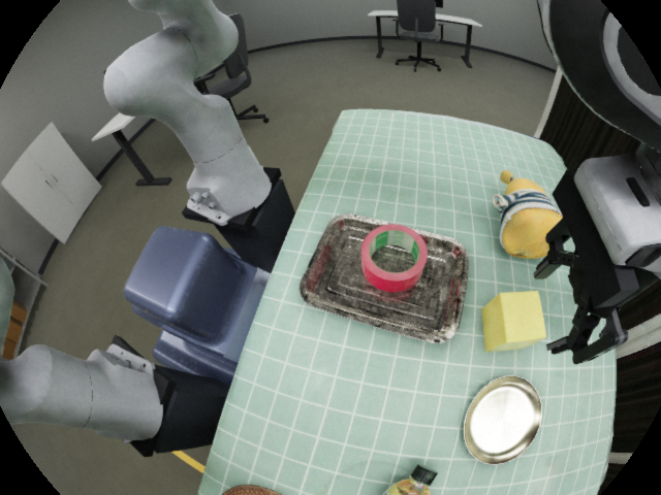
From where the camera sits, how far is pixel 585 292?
0.137m

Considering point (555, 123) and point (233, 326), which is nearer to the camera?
point (233, 326)

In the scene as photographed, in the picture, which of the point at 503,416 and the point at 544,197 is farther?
the point at 544,197

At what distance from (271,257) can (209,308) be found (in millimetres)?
202

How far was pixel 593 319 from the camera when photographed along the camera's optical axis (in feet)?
0.455

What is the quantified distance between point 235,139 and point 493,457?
0.660 m

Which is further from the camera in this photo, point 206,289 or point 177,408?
point 206,289

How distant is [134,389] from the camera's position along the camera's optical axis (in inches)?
10.70

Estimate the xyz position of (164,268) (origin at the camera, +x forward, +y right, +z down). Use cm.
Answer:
(43.9, -33.9, 4.3)

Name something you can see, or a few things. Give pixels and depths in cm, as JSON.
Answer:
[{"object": "yellow plush toy", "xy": [530, 230], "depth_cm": 30.5}, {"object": "yellow cube", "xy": [510, 323], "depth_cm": 26.2}, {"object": "tray", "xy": [338, 294], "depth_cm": 39.6}, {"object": "dish", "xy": [510, 400], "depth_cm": 25.7}, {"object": "red tape", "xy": [403, 279], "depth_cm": 34.6}]

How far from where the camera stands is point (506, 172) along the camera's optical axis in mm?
409

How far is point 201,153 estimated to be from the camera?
0.378m

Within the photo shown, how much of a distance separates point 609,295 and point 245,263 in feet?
2.182

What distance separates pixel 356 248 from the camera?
1.436 ft

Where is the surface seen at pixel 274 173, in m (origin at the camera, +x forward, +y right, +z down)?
(0.553, -0.129, -0.169)

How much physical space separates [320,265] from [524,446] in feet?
1.473

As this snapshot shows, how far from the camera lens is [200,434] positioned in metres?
0.389

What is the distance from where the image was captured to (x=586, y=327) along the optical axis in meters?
0.139
